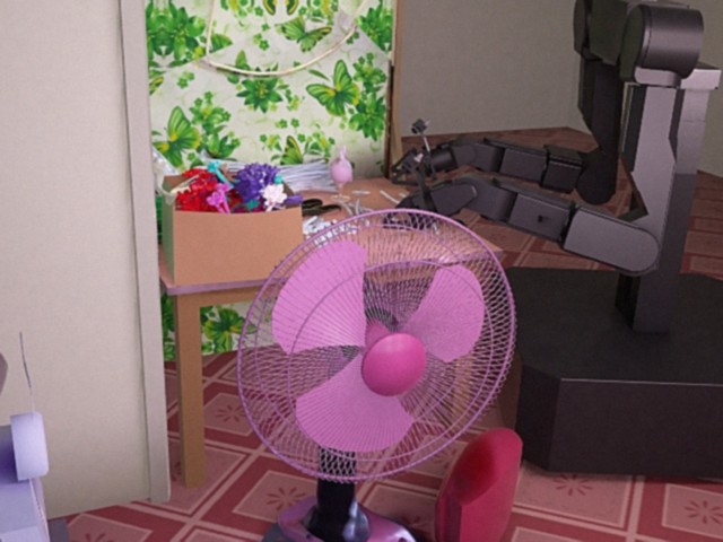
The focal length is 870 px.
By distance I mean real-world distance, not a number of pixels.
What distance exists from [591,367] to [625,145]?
440 mm

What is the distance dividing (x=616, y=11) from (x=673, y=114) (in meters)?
0.26

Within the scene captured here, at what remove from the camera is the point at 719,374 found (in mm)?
1686

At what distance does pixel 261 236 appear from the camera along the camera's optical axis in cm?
150.8

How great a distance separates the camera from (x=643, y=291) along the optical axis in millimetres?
1828

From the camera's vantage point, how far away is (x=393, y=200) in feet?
6.70

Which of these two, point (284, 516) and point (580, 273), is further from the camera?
point (580, 273)

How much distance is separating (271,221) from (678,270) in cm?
87.8

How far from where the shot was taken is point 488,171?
2022 mm

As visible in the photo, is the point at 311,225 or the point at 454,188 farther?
the point at 311,225

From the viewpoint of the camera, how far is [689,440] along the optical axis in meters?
1.69

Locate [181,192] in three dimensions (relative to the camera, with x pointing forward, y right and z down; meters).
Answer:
(1.521, -0.317, -0.138)

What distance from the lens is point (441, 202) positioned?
1.61m

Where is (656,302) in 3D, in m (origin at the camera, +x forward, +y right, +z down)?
(1.836, 0.627, 0.066)

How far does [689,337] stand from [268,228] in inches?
37.40

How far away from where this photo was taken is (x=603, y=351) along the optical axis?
1761 millimetres

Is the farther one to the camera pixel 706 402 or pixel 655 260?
pixel 706 402
